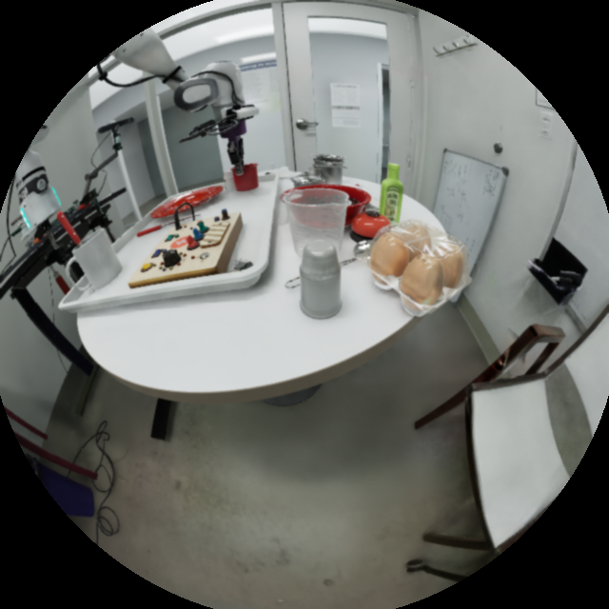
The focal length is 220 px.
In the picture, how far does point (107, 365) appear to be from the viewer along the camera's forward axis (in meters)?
0.180

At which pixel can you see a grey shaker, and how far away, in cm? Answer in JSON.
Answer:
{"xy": [313, 302], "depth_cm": 20.6}

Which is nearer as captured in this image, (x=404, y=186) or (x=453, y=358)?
(x=453, y=358)

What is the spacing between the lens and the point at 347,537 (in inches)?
17.36

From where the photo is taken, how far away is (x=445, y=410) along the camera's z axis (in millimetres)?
573

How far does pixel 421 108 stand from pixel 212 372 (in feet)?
6.656

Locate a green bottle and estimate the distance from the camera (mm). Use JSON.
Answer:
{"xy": [388, 204], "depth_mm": 340}

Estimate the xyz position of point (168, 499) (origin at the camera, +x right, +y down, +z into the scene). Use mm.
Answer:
(-557, 800, 517)

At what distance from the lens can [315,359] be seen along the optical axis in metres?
0.186

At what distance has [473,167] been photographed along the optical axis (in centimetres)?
79.4

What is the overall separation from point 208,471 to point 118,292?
31.68 inches

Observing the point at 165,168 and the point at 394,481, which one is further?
the point at 165,168

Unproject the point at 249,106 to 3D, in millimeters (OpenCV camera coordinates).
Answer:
(-134, -487, 369)

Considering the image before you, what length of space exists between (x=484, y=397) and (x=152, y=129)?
7.916 feet

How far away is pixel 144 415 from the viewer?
79.2 centimetres

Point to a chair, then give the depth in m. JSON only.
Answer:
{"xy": [517, 415], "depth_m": 0.349}

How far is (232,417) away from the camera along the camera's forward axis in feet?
2.695

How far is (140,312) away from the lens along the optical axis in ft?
0.802

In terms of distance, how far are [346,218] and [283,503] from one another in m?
0.901

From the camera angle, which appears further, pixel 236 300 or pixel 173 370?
pixel 236 300

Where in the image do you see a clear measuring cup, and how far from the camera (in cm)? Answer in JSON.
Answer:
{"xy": [329, 221], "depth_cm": 24.1}

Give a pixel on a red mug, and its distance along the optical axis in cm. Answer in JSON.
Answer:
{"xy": [251, 182], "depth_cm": 60.0}
